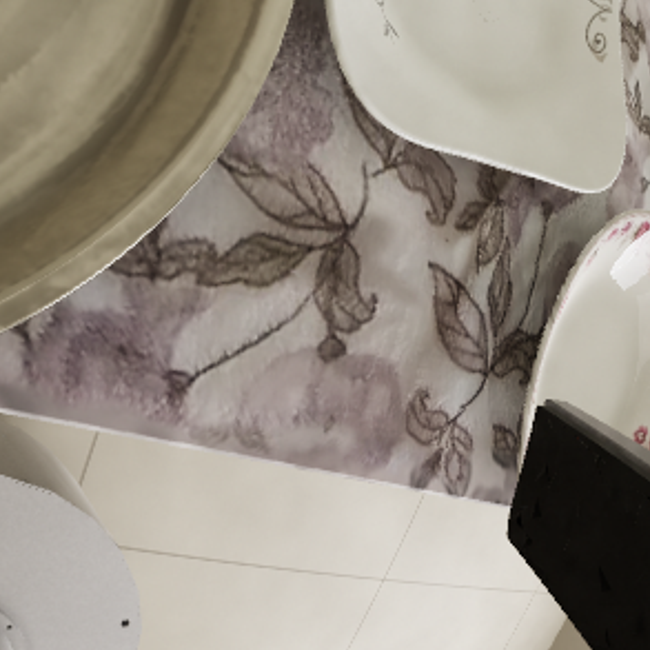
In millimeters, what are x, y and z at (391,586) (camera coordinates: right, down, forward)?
(180, 621, 1441)

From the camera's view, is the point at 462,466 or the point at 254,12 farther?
the point at 462,466

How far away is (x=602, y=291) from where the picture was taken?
1.031 ft

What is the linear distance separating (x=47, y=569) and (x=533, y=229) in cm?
62.9

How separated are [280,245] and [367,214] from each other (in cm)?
3.7

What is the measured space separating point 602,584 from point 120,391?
147mm

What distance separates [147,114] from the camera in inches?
6.12

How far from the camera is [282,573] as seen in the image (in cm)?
122.4

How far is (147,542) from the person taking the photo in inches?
40.29

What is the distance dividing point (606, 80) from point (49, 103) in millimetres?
236

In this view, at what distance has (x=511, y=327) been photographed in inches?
11.09

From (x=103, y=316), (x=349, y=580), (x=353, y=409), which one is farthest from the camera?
(x=349, y=580)

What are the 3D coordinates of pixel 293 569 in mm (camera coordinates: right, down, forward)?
(-54, 501, 1239)

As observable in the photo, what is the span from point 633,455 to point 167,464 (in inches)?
40.12

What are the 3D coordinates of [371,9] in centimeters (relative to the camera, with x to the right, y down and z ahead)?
(1.9, -10.0, 18.7)

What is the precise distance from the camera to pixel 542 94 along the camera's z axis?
25.3 centimetres

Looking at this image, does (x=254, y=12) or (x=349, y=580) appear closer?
(x=254, y=12)

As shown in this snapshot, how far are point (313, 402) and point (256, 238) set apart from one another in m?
0.06

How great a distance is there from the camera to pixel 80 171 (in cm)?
15.2

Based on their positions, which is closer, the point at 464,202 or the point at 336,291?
the point at 336,291

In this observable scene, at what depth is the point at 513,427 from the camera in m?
0.30

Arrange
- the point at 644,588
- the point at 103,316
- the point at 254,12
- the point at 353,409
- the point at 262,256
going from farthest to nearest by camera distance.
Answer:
the point at 353,409
the point at 262,256
the point at 103,316
the point at 254,12
the point at 644,588

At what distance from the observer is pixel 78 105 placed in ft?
0.51
